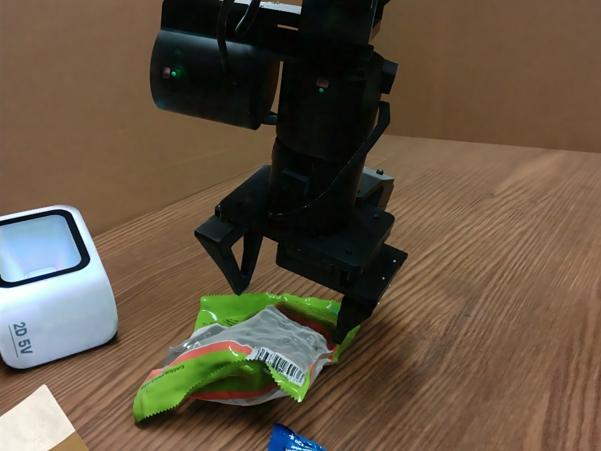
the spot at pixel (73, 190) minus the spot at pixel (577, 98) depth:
-22.4 cm
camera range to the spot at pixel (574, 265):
56.8 cm
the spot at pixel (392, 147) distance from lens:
102.2 cm
